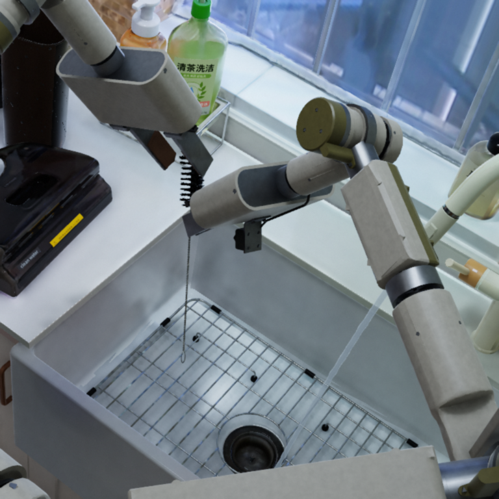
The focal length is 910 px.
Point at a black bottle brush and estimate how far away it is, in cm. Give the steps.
Location: (195, 179)
Edges: (180, 183), (202, 184)
Apparent size = √((202 − 180)² + (184 − 183)²) = 22 px
Real size ≈ 2.7 cm
Depth = focal length × real size ÷ apparent size = 910 × 2.7 ÷ 22 = 111.7 cm
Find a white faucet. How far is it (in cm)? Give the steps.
Location: (472, 185)
Edges: (456, 190), (471, 205)
Apparent size = √((471 − 456)² + (205 − 190)²) = 21 px
Real size ≈ 2.8 cm
Depth = focal length × real size ÷ apparent size = 910 × 2.8 ÷ 21 = 121.3 cm
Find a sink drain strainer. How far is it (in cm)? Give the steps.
Location: (260, 454)
Edges: (231, 456), (274, 449)
Apparent size = √((274 − 231)² + (456 − 449)²) = 44 px
Real size ≈ 7.7 cm
Depth = focal length × real size ÷ apparent size = 910 × 7.7 ÷ 44 = 159.2 cm
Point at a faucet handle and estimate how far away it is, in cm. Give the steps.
Location: (475, 271)
Edges: (458, 277), (470, 258)
Apparent size = √((470 − 458)² + (277 − 258)²) = 22 px
Real size ≈ 3.4 cm
Depth = focal length × real size ÷ apparent size = 910 × 3.4 ÷ 22 = 140.6 cm
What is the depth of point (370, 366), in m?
1.593
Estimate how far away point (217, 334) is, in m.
1.715
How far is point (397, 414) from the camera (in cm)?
162.2
